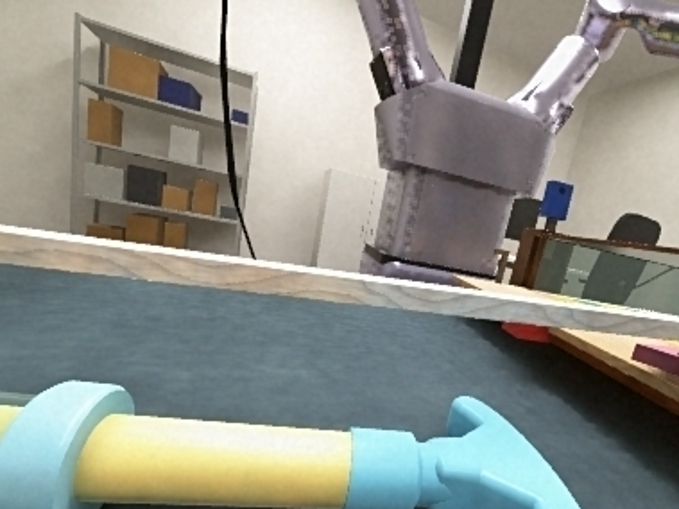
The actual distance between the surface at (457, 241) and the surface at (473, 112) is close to nineteen centimetres.
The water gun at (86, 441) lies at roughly eight centimetres from the camera.
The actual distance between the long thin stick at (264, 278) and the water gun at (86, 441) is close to five centimetres.
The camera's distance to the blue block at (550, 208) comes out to thirty-eight centimetres.
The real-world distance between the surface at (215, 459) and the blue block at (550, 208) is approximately forty-two centimetres.
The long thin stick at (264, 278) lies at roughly eleven centimetres from the camera.
